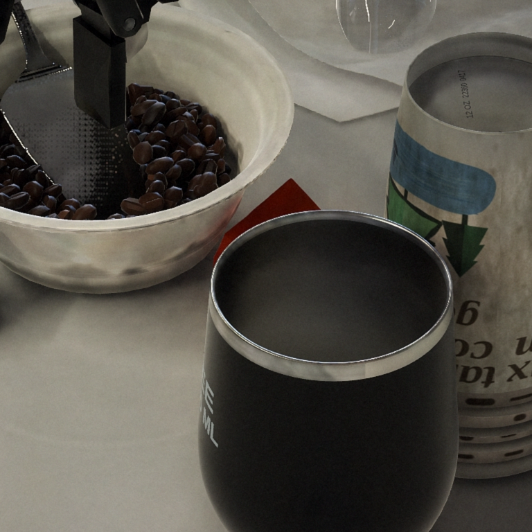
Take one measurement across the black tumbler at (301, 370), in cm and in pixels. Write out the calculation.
True size ~ 8.3 cm
Endpoints: (202, 370), (456, 370)
Size in the image = 456 - 202 = 254 px
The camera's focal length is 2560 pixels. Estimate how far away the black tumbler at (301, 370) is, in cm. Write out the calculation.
Distance from the camera = focal length * true size / size in the image = 2560 * 8.3 / 254 = 83.7 cm
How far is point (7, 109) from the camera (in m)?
1.04
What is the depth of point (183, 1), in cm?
116.2
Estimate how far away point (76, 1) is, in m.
0.89
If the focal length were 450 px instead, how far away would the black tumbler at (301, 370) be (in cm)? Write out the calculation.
Distance from the camera = focal length * true size / size in the image = 450 * 8.3 / 254 = 14.7 cm
